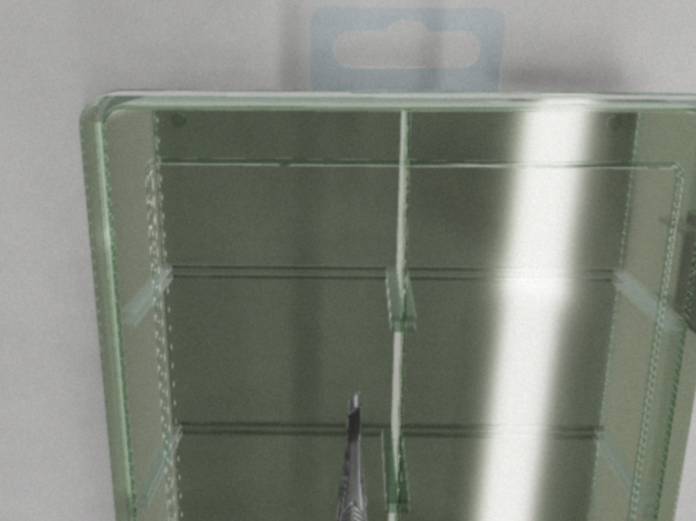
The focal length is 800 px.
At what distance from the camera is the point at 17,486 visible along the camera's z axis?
241mm

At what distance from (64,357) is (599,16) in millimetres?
171

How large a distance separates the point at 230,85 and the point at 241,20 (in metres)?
0.016

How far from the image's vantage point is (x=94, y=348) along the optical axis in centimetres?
22.9

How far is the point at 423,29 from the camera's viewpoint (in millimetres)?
204

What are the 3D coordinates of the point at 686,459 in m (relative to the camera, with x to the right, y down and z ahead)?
(0.100, 0.059, 0.238)

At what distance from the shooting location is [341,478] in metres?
0.184

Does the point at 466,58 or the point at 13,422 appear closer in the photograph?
the point at 466,58

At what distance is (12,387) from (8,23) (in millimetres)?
102

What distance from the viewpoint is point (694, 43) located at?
0.672 ft

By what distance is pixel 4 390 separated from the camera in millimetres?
232

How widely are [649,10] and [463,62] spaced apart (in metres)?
0.047

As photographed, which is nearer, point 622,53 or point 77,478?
point 622,53

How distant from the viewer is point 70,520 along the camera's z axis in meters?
0.245

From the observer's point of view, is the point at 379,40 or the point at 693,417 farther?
the point at 693,417

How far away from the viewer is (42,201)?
21.7 cm

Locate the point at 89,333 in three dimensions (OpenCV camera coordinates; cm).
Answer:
(-7.4, 2.1, 22.7)

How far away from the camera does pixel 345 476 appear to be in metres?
0.176

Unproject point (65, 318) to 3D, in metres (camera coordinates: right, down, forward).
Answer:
(-0.080, 0.017, 0.226)
